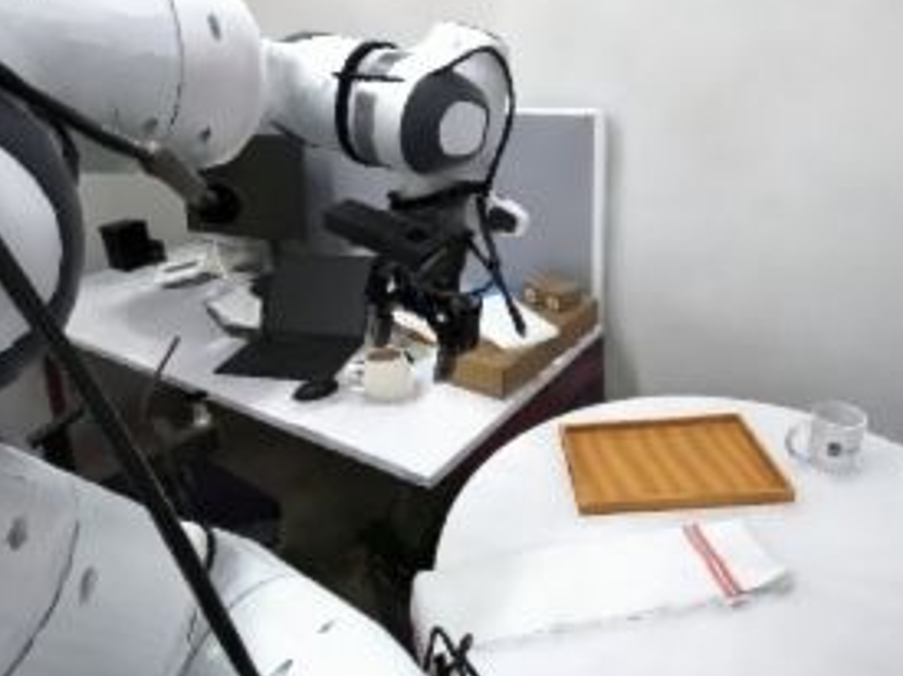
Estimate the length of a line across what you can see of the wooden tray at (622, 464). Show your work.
Real size ≈ 33.0 cm
Edges: (575, 467), (757, 455)
Size in pixels = √((757 - 575)² + (467 - 455)²) = 182 px
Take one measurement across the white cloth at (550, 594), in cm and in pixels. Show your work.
Real size ≈ 52.3 cm
Edges: (410, 622), (764, 553)
Size in pixels = √((764 - 410)² + (622 - 553)²) = 361 px
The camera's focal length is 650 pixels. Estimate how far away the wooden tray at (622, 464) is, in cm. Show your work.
Depth = focal length × real size / size in pixels = 650 × 33.0 / 182 = 117.9 cm
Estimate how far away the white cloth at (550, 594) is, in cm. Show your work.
Depth = focal length × real size / size in pixels = 650 × 52.3 / 361 = 94.2 cm
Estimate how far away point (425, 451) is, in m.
1.26
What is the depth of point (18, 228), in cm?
18.6
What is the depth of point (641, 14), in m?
1.44
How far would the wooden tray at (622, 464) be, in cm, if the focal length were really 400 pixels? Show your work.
Depth = focal length × real size / size in pixels = 400 × 33.0 / 182 = 72.5 cm
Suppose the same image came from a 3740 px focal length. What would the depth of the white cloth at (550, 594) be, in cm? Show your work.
Depth = focal length × real size / size in pixels = 3740 × 52.3 / 361 = 541.8 cm
